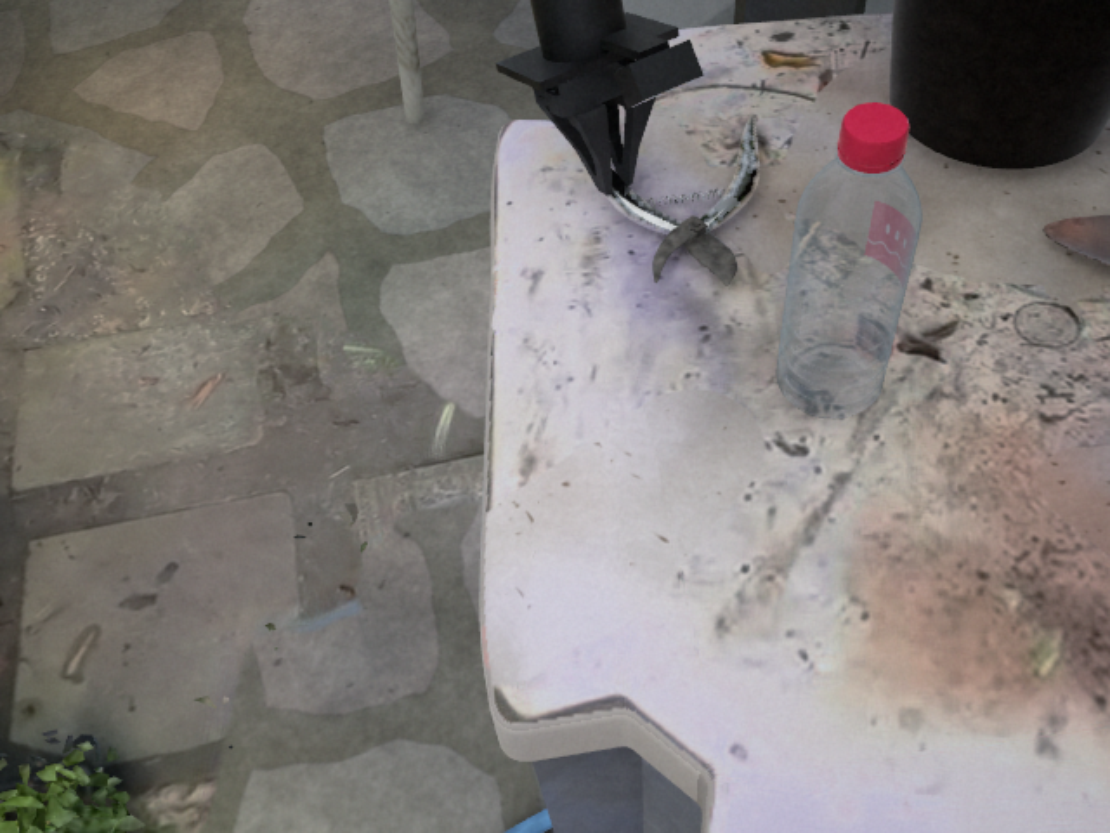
Question: Calculate the distance from the clear water bottle near (x=850, y=341) to the garden trowel near (x=1091, y=236). In millimeters, please. Answer in a sentence.
Answer: They're about 248 mm apart.

Question: Determine the physical width of the clear water bottle near (x=850, y=341). In millimeters, please. Tell me briefly.
Answer: Close to 61 mm.

Question: I want to know how far the clear water bottle near (x=850, y=341) is from the camera. In millimeters, please. Answer in a sentence.
Answer: It's 625 mm away.

Question: Depth of the garden trowel from the viewer, in millimeters? Tell me briefly.
Answer: About 761 mm.

